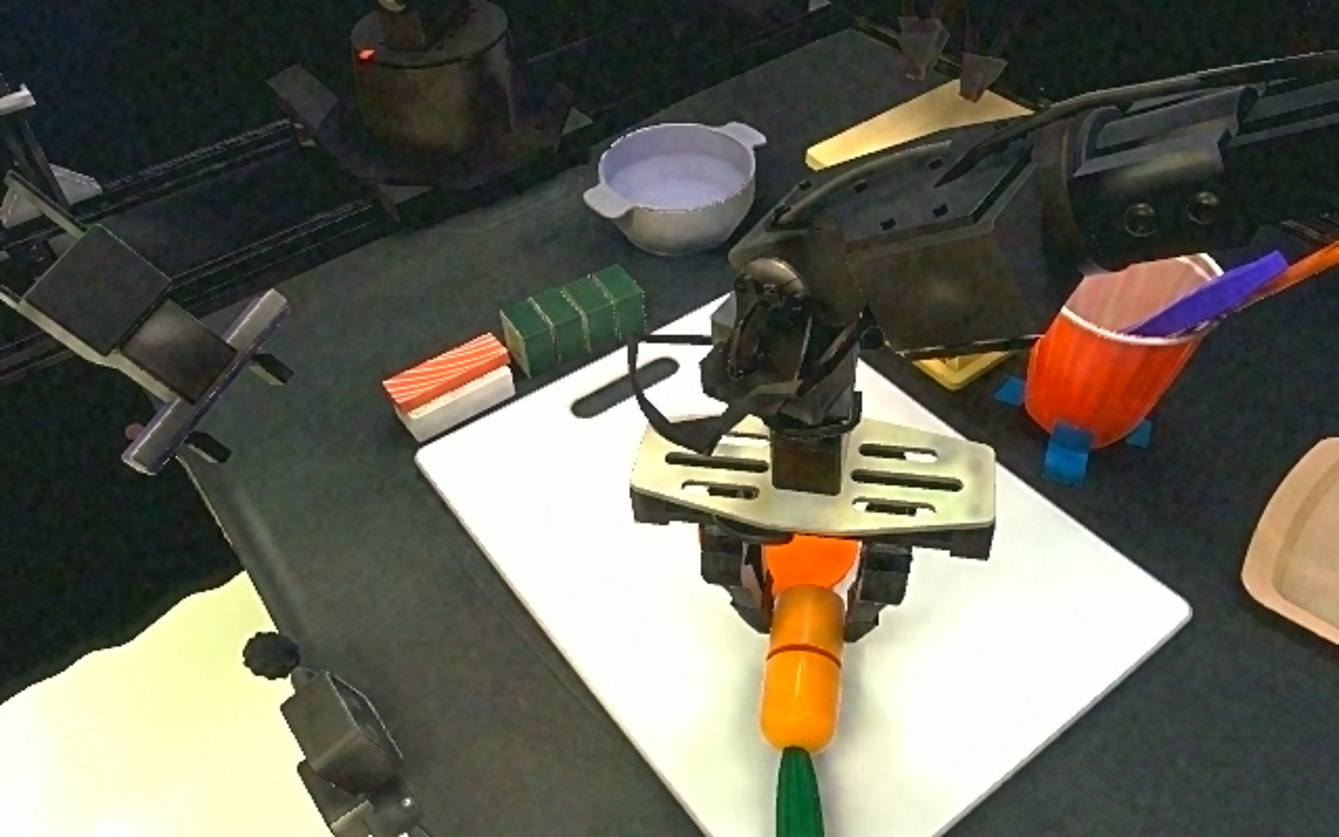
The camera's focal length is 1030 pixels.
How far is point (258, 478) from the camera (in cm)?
63.4
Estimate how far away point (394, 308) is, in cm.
74.5
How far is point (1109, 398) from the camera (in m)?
0.57
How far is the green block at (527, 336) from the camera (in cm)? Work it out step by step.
Real size ≈ 4.9 cm
Edge pixels: (514, 304), (543, 372)
Size in the image = √((543 − 514)² + (372 − 304)²) = 74 px
Distance from the camera = focal length × real size ÷ size in the image = 1030 × 4.9 ÷ 74 = 68.2 cm
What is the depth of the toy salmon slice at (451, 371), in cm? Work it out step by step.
Real size ≈ 7.9 cm
Edge pixels: (391, 399), (504, 347)
Size in the image = √((504 − 391)² + (399 − 347)²) = 124 px
Distance from the camera = focal length × real size ÷ size in the image = 1030 × 7.9 ÷ 124 = 65.6 cm
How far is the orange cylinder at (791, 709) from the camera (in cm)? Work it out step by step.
Real size ≈ 3.6 cm
Edge pixels: (759, 706), (838, 714)
Size in the image = √((838 − 759)² + (714 − 706)²) = 79 px
Distance from the camera = focal length × real size ÷ size in the image = 1030 × 3.6 ÷ 79 = 46.9 cm
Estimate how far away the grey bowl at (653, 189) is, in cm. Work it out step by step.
Real size ≈ 12.1 cm
Edge pixels: (598, 167), (752, 200)
Size in the image = √((752 − 598)² + (200 − 167)²) = 157 px
Distance from the camera = focal length × real size ÷ size in the image = 1030 × 12.1 ÷ 157 = 79.4 cm
